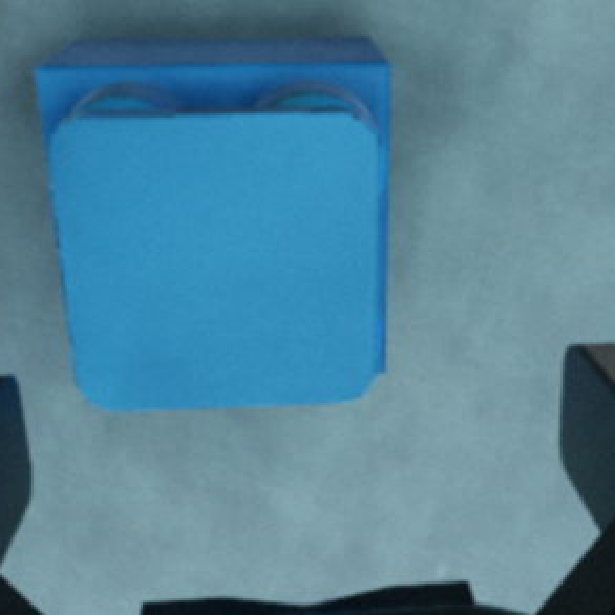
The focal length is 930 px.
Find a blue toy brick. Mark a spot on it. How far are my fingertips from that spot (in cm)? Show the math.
Where the fingertips would meet: pixel (296, 399), depth ≈ 15.3 cm
Blue toy brick: pixel (173, 280), depth ≈ 15.8 cm
Ahead = object depth - fingertip depth = 15.8 - 15.3 = 0.5 cm
Right of the fingertips ≈ -2.1 cm
Down from the fingertips ≈ -2.0 cm
Total distance = √(ahead² + right² + down²) = √(0.5² + (-2.1)² + (-2.0)²) = 2.9 cm
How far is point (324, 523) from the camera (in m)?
0.251
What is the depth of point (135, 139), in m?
0.149
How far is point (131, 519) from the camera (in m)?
0.246
